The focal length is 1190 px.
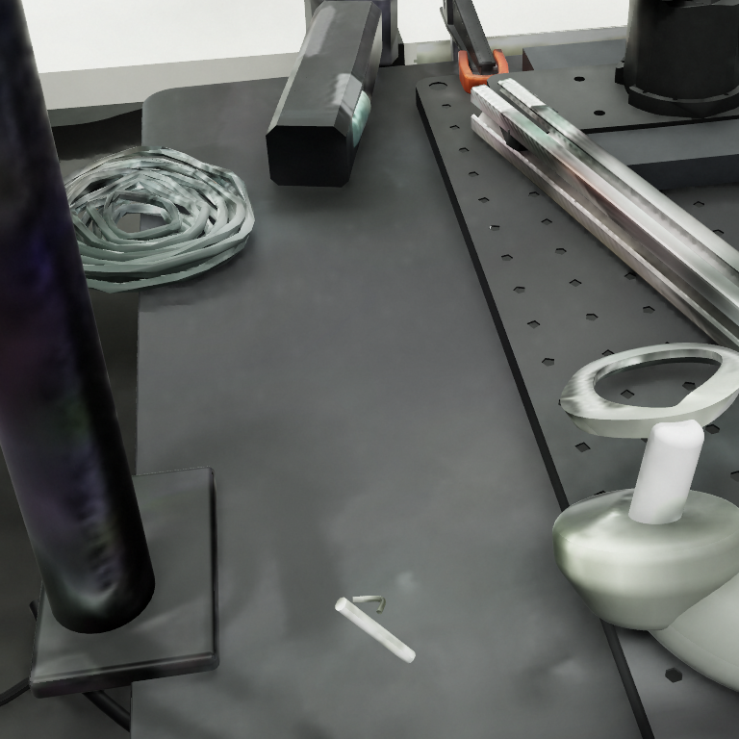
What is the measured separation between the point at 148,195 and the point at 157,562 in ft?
0.77

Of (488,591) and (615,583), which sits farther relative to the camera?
(488,591)

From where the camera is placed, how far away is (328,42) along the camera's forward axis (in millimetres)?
677

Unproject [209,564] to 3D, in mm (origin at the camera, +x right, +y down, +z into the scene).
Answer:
(-55, 67, 422)

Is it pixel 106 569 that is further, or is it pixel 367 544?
pixel 367 544

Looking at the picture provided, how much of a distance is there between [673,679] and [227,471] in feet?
0.61

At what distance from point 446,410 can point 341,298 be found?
0.09m

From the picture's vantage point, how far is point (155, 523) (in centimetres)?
43.8

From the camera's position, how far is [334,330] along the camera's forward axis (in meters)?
0.53

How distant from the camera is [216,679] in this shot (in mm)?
393

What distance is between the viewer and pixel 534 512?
43.9cm

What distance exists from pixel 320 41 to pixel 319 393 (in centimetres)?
26.9

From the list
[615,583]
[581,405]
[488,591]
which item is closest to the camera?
[615,583]

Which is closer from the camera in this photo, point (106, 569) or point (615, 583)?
point (615, 583)

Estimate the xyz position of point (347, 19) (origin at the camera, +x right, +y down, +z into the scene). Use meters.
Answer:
(-0.013, -0.208, 0.700)

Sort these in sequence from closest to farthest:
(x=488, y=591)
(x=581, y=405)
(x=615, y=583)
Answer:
(x=615, y=583), (x=581, y=405), (x=488, y=591)

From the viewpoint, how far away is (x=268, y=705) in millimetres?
384

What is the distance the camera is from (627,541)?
1.149ft

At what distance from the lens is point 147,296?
1.823 ft

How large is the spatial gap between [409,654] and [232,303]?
24.6cm

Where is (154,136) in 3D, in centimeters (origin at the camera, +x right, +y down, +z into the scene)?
(-12.2, -13.2, 67.5)

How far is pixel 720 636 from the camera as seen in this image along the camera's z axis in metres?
0.35

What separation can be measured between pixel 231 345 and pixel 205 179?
121mm
